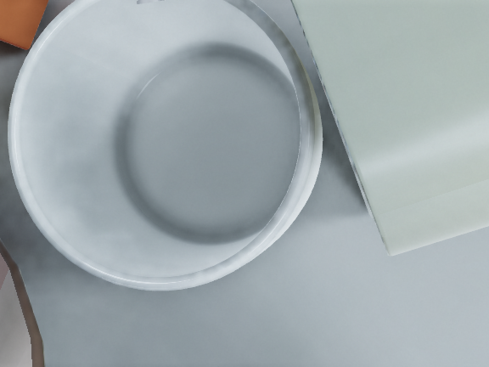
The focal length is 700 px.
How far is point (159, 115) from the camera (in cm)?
18.6
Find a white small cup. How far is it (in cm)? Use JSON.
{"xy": [136, 97], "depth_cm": 18.7}
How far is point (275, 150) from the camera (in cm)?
17.9
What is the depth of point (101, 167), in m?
0.177
